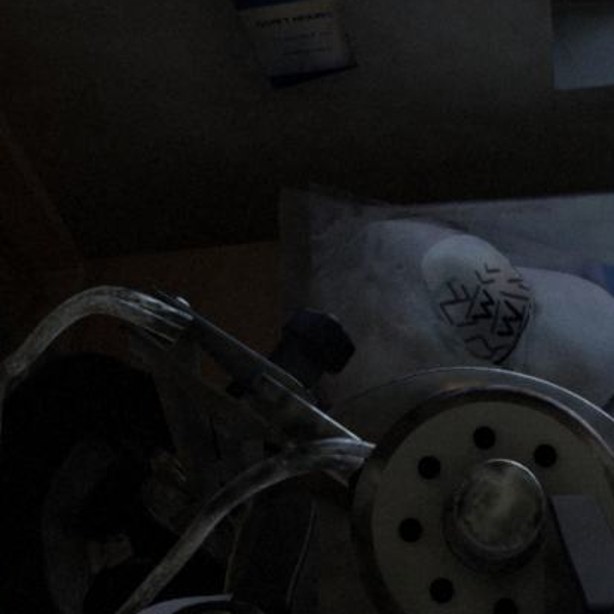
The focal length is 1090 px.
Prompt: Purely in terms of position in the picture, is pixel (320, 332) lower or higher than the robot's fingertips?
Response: higher

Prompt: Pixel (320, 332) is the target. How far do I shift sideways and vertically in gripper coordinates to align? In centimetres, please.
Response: 2.4 cm to the left / 1.7 cm up

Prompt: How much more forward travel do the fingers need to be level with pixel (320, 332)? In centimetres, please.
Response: 8.9 cm

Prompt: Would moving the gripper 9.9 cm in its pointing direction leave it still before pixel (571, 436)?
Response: no

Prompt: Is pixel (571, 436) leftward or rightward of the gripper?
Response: right

